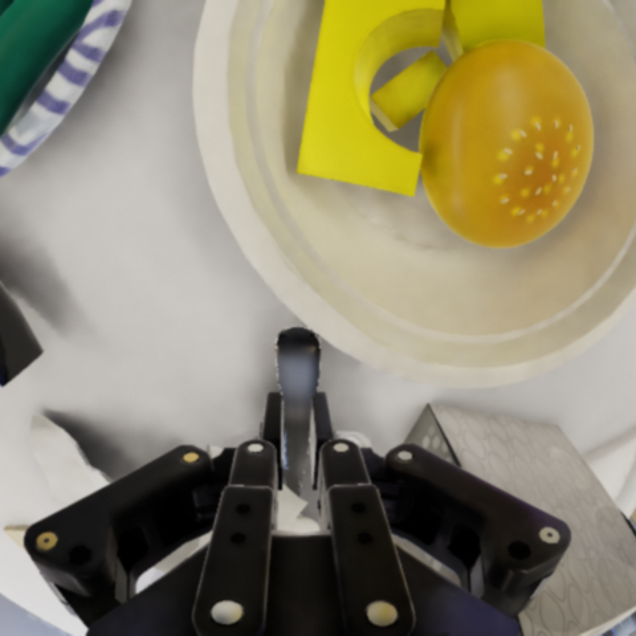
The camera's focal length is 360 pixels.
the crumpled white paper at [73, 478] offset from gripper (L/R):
Left: 13.6 centimetres
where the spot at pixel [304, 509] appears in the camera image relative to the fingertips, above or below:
Below
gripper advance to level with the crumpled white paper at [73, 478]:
1.7 centimetres
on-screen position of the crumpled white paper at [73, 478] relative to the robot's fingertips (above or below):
Below
